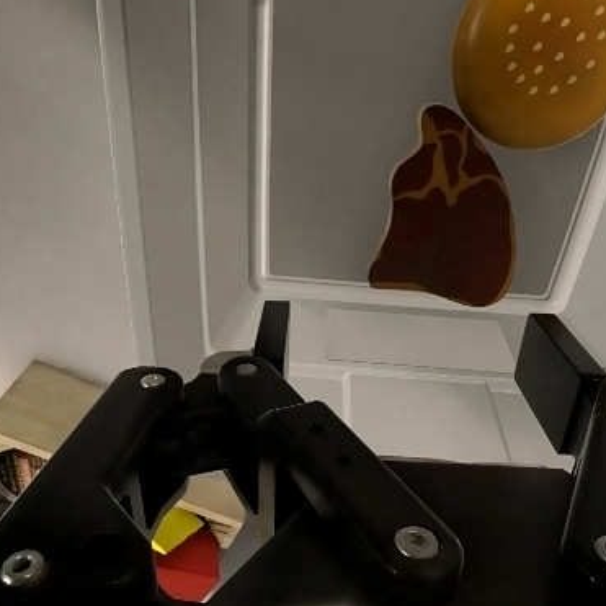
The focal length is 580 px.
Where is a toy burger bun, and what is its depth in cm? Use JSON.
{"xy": [561, 66], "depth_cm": 21.8}
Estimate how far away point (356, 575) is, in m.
0.076
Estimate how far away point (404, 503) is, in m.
0.079
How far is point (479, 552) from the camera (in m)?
0.080
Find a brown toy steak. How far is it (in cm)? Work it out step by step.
Position in the image: (464, 237)
Edges: (434, 293), (475, 132)
Size in the image = √((475 - 434)² + (293 - 132)²) = 166 px
True size ≈ 7.0 cm
Distance = focal length · true size / size in the image = 580 · 7.0 / 166 = 24.5 cm
